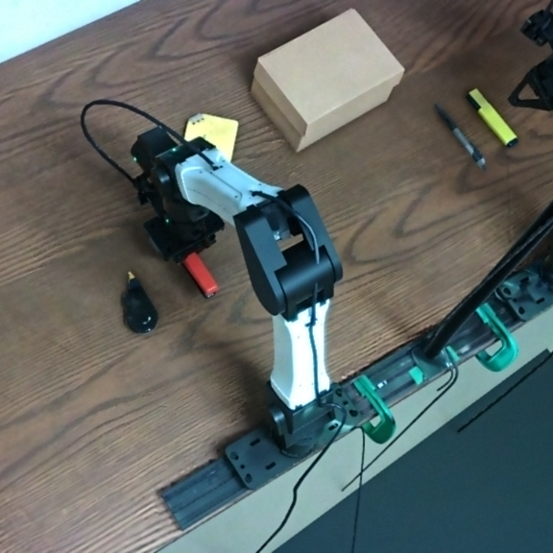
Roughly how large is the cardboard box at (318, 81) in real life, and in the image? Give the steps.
Real span ~ 21.9 cm
Edges: (265, 112), (384, 44)
Apparent span = sqrt((384 - 265)**2 + (112 - 44)**2) = 137 px
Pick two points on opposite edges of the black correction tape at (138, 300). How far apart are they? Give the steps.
Real span ~ 8.7 cm
Edges: (137, 280), (143, 335)
Apparent span = sqrt((143 - 137)**2 + (335 - 280)**2) = 55 px
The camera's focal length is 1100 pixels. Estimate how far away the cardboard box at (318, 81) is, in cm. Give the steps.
Depth = focal length * real span / apparent span = 1100 * 21.9 / 137 = 175.8 cm
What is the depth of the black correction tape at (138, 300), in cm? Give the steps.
Depth = focal length * real span / apparent span = 1100 * 8.7 / 55 = 174.0 cm
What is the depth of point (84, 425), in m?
1.588
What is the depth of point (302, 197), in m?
1.250
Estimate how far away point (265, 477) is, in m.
1.542
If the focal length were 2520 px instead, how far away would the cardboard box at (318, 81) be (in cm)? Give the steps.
Depth = focal length * real span / apparent span = 2520 * 21.9 / 137 = 402.8 cm
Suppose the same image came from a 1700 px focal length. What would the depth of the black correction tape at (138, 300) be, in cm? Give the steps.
Depth = focal length * real span / apparent span = 1700 * 8.7 / 55 = 268.9 cm
